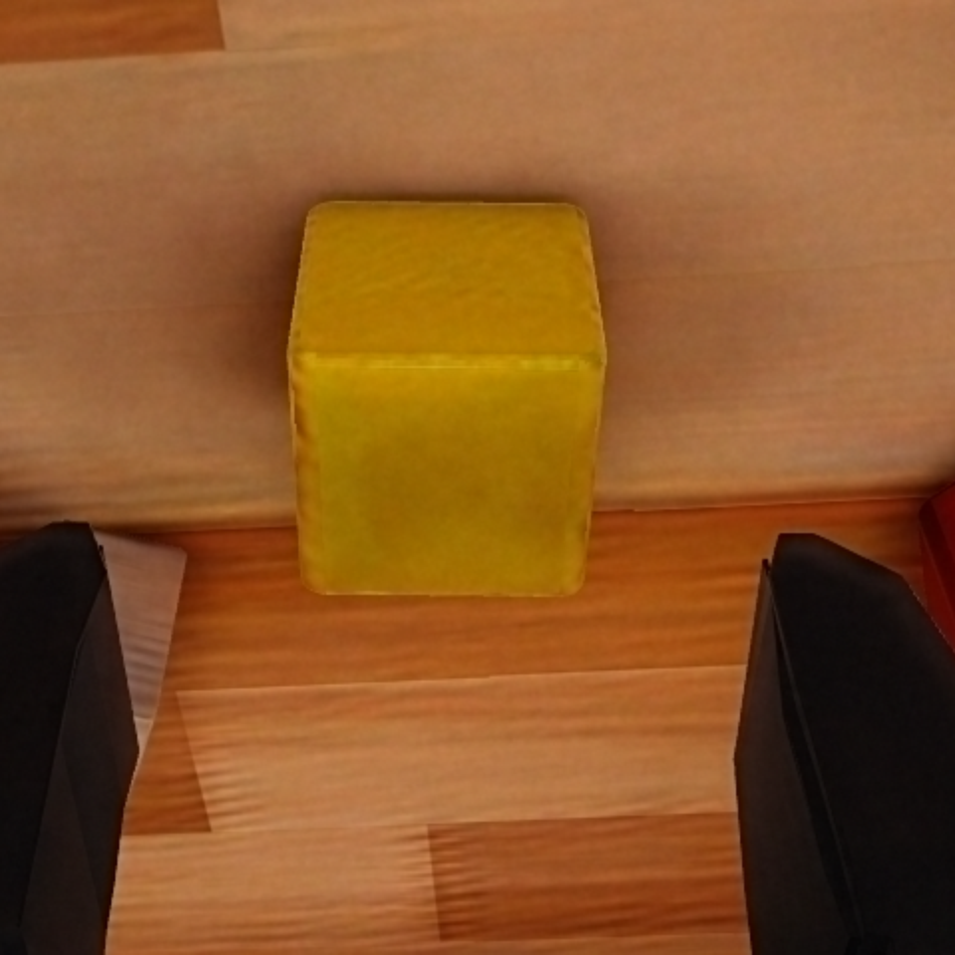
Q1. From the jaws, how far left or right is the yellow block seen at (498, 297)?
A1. 6 mm right.

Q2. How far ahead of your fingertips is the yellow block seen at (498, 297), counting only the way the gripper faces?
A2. 30 mm.

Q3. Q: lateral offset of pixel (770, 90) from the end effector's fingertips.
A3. 33 mm right.

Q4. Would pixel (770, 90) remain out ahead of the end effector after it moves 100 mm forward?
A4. No.

